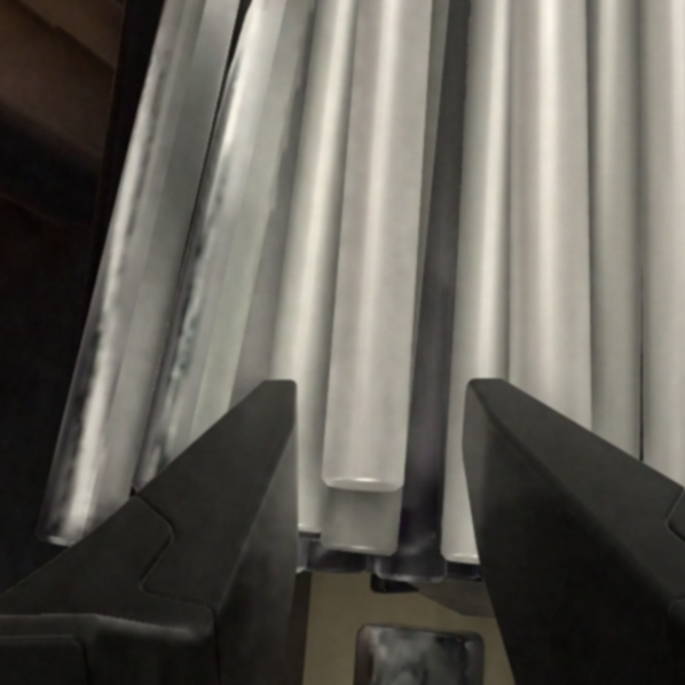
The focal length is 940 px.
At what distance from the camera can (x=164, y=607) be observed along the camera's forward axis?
60 mm

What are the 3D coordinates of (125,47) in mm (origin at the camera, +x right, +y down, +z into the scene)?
(-41, -55, 176)

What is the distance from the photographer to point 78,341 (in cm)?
16.4

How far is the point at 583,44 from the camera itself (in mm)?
164

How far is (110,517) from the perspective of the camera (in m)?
0.07

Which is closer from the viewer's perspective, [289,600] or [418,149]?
[289,600]

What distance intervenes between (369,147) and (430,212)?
0.95 inches

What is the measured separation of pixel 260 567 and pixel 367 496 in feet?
0.25

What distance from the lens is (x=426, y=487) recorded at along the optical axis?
0.540 ft

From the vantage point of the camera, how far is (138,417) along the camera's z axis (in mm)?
150

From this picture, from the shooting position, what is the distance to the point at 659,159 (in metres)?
0.16

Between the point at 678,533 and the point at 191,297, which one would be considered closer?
the point at 678,533

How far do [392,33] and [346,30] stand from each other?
0.63 inches

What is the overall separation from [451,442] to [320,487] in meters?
0.02

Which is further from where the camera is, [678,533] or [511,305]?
[511,305]

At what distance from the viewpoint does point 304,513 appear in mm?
153

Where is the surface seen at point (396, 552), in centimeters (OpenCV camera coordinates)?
(0.9, 3.7, 16.2)

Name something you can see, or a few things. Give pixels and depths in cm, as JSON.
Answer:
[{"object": "metal rods", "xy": [160, 209], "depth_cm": 15.5}]
